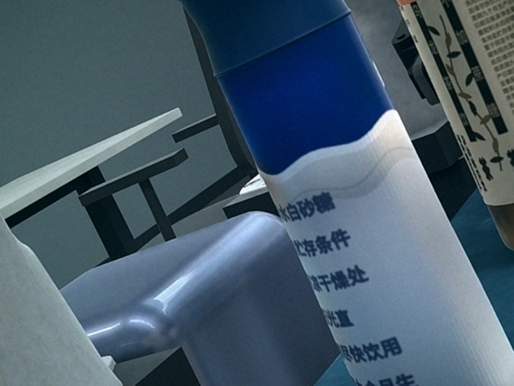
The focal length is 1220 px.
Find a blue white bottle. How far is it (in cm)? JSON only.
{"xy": [368, 204], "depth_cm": 36.0}
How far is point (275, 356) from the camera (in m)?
0.803
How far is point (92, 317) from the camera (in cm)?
75.7
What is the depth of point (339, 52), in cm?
35.8
